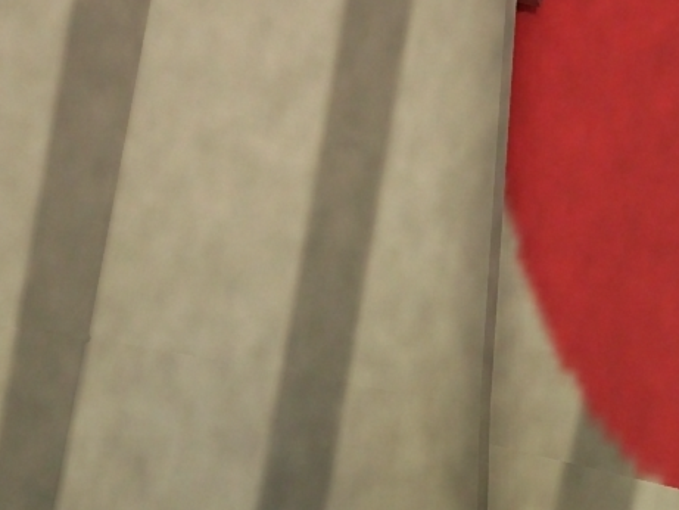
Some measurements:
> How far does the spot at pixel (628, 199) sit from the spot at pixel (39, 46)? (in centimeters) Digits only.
6.1
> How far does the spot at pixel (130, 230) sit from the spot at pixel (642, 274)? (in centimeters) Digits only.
5.2
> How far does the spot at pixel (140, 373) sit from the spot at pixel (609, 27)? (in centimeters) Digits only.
6.0
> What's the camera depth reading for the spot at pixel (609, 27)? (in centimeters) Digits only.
13.5
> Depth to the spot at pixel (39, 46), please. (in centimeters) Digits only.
12.6
